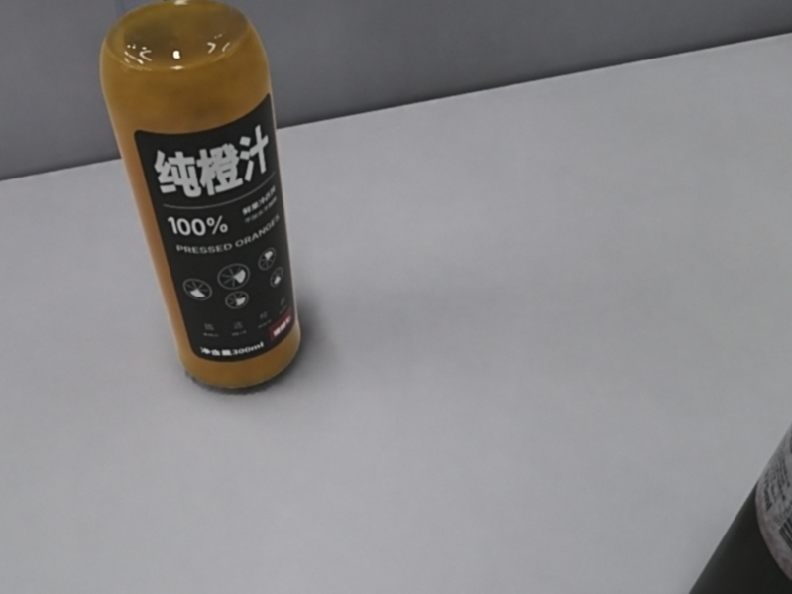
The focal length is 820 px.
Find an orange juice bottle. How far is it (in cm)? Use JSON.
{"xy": [192, 183], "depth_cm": 26.3}
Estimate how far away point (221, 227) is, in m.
0.278
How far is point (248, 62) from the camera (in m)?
0.248
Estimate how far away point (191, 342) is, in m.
0.325
